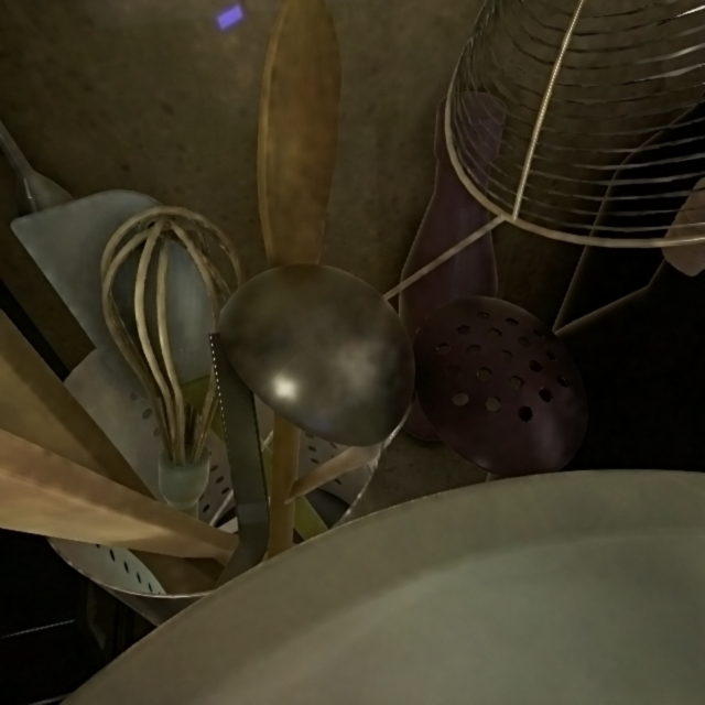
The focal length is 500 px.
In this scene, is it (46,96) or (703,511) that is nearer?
(703,511)

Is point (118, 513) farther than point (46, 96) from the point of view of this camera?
No

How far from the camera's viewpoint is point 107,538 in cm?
13.7

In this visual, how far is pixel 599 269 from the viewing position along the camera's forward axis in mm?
272

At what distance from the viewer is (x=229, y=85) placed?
0.677 ft

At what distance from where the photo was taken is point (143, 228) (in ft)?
0.556

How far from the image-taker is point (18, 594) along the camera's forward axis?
23.2cm

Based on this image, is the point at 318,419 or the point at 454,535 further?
the point at 318,419

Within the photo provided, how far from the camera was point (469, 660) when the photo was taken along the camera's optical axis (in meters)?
0.065

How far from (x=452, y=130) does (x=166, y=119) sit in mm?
122

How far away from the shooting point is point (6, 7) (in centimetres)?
17.4

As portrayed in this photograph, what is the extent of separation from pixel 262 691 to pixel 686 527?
65 millimetres

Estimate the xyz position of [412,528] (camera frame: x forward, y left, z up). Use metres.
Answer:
(0.080, -0.010, -0.028)

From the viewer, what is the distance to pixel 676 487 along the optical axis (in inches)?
3.26

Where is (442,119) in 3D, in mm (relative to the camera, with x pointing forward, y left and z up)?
(204, -37, 95)

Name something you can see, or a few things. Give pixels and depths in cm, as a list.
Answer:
- steel ladle [333, 368]: 11.5 cm
- whisk [193, 463]: 21.6 cm
- skimmer [559, 435]: 14.5 cm
- wooden spoon [292, 123]: 14.6 cm
- wire sieve [488, 4]: 15.4 cm

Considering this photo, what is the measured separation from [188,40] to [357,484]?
0.229 metres
